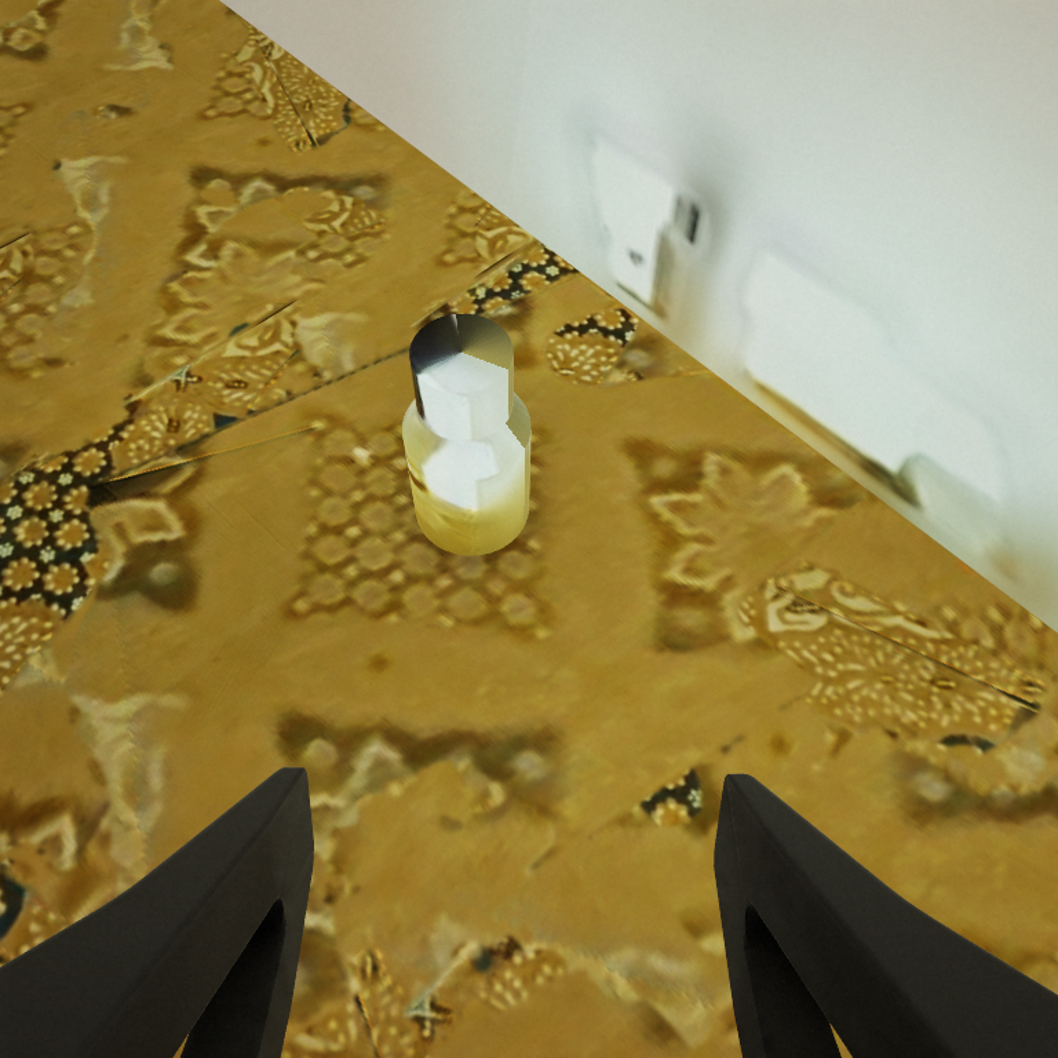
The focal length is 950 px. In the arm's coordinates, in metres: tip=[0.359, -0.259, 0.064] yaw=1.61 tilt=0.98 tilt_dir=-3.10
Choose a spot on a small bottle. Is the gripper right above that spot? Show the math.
Small bottle: at (475, 486)
Spot straight below the gripper: (514, 941)
Offset right in the image ~ -0.010 m
Offset up in the image ~ 0.099 m
Image right, in the arm's axes = (cos(yaw), sin(yaw)) = (cos(1.61), sin(1.61)) = (-0.039, 0.999)
Image up, in the arm's axes = (-sin(yaw), cos(yaw)) = (-0.999, -0.039)
Move = offset right * image right + offset up * image up = -0.010 * (-0.039, 0.999) + 0.099 * (-0.999, -0.039) = (-0.099, -0.014) m
Target = tip + move = (0.359, -0.259) + (-0.099, -0.014) = (0.260, -0.273) m
Distance to move = sqrt((-0.099)**2 + (-0.014)**2) = 0.100 m
Lined up (within 0.02 m)? 0.100 >= 0.02, so no
